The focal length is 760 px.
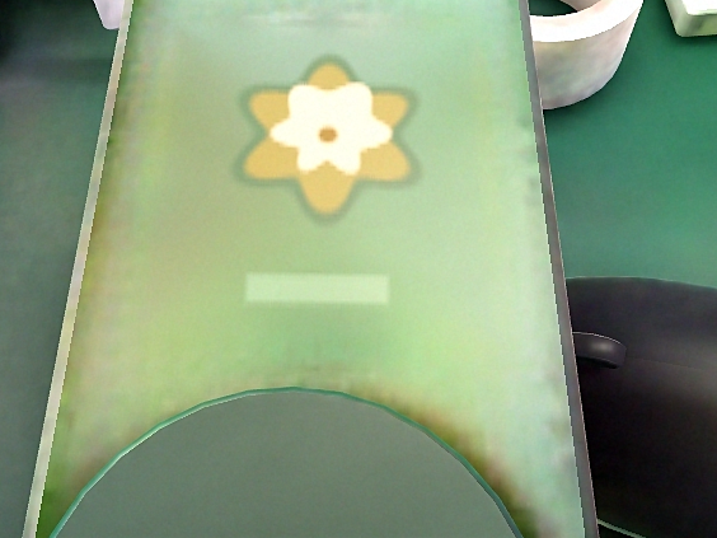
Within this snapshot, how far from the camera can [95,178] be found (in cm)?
12.0

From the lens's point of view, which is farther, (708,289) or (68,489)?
(708,289)

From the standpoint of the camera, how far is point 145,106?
127 mm

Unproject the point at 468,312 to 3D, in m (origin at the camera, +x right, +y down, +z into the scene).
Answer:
(0.016, 0.006, 0.112)

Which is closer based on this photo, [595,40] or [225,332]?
[225,332]

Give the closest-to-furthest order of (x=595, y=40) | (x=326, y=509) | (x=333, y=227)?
(x=326, y=509), (x=333, y=227), (x=595, y=40)

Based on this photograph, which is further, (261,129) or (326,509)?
(261,129)

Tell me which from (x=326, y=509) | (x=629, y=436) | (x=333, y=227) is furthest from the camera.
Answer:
(x=629, y=436)

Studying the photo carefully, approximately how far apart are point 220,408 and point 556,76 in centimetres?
14.4

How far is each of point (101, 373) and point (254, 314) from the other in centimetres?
2.3

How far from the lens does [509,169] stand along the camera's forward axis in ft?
0.404

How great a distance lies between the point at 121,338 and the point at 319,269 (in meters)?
0.030

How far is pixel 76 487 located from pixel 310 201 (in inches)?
2.10

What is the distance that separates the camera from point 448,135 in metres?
0.126

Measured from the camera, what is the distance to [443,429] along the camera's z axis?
0.341 ft

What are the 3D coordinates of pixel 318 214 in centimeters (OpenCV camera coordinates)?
(-0.6, -0.9, 11.8)

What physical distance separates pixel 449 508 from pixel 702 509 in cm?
7.0

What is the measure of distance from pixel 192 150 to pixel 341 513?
62mm

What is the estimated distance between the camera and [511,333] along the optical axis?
0.110 meters

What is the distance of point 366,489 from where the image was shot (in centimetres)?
9.7

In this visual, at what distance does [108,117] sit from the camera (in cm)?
12.6

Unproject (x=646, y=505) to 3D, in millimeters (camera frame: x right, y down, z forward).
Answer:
(54, 45, 146)

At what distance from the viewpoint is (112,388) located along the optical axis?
10.5 centimetres
